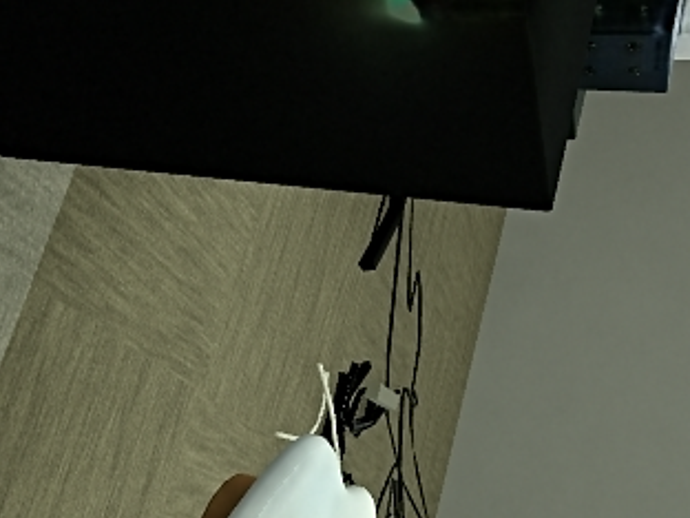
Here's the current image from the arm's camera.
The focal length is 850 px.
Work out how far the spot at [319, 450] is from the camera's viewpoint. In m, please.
0.119
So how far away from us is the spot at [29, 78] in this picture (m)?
0.633
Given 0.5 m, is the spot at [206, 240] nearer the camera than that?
no
